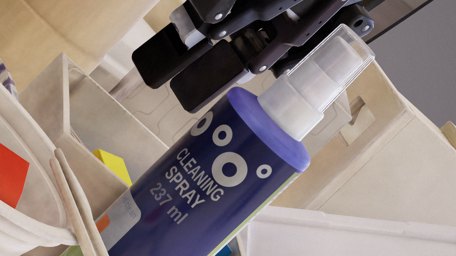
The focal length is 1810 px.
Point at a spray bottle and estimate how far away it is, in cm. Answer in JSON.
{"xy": [265, 145], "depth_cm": 79.9}
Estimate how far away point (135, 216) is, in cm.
81.5
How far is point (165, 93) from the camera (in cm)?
110.5
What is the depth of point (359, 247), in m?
1.19
